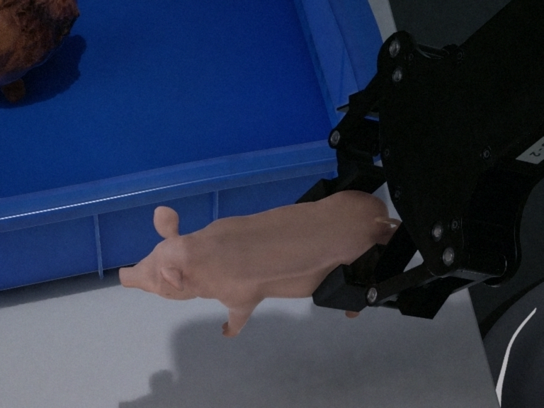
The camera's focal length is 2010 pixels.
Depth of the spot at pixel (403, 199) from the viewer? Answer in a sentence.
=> It's 65.0 cm away.
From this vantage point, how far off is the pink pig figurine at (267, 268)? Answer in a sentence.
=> It's about 67.6 cm away.
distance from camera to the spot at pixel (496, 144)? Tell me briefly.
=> Around 61.7 cm.
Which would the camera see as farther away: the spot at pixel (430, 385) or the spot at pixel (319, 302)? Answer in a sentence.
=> The more distant is the spot at pixel (430, 385).
